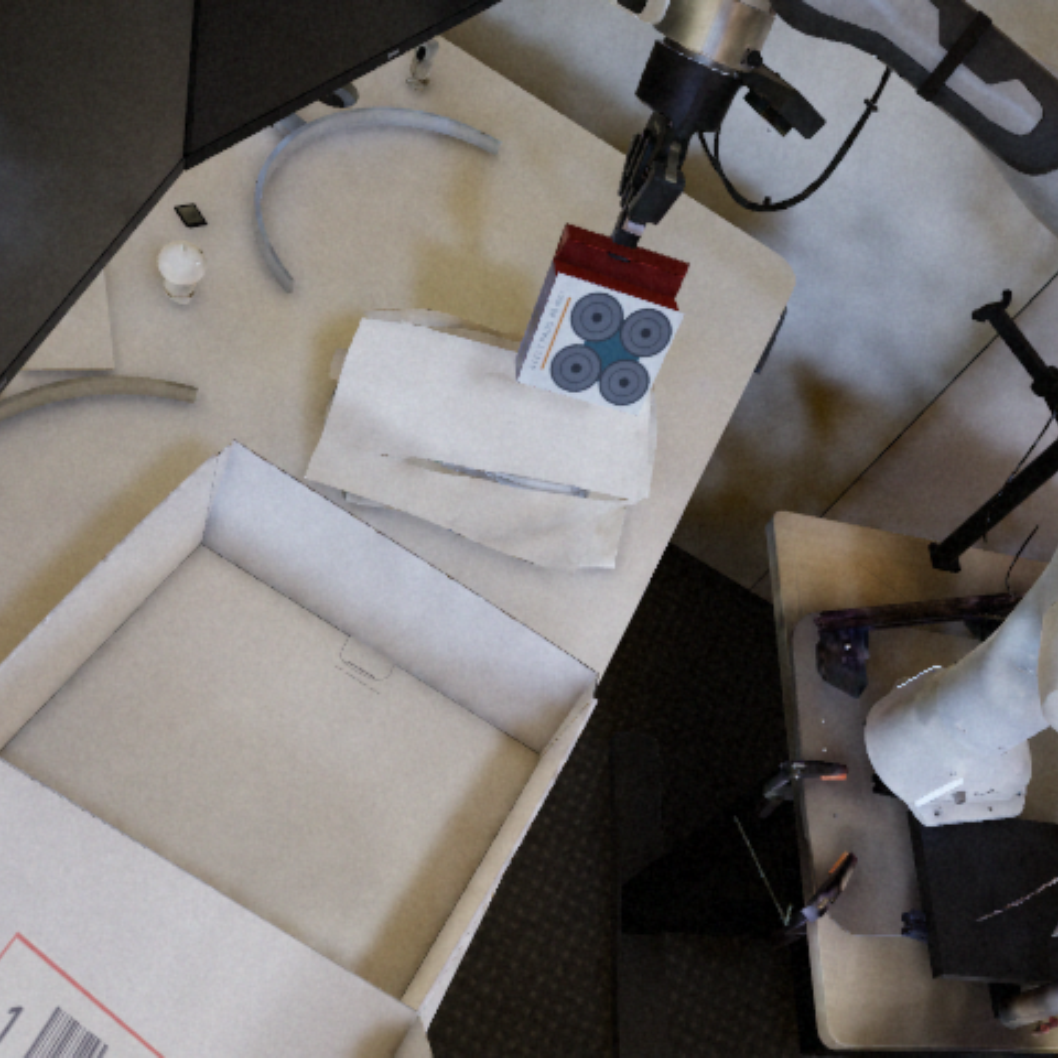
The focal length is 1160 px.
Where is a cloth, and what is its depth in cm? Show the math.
Pixel: (393, 391)
Endpoints: (339, 377), (647, 493)
Size in the image = √((647 − 339)² + (493 − 377)²) = 329 px
Physical size ≈ 33.4 cm
Depth = focal length × physical size ÷ size in the image = 1160 × 33.4 ÷ 329 = 117.8 cm
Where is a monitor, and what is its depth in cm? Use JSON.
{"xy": [245, 65], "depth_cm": 105.3}
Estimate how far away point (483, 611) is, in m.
1.032
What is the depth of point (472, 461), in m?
1.154
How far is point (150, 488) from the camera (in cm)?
110.5
